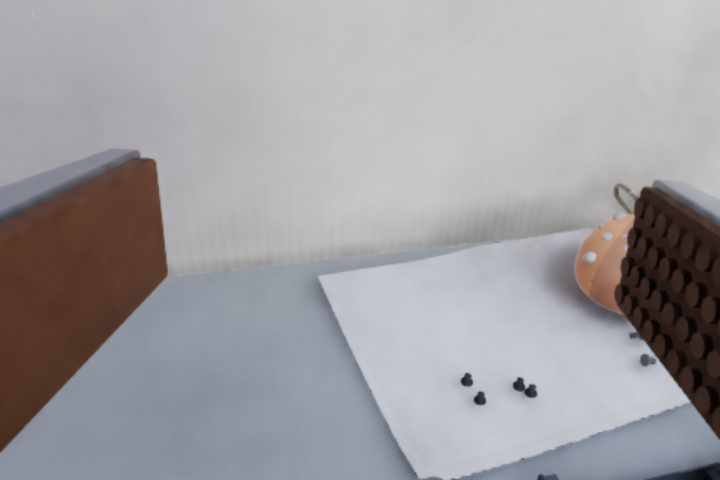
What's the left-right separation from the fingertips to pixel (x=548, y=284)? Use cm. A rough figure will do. right by 8 cm
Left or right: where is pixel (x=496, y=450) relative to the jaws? right
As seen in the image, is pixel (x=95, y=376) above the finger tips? no
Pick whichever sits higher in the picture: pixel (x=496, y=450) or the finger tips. the finger tips
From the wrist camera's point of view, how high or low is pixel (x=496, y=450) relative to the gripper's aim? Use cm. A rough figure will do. down by 11 cm
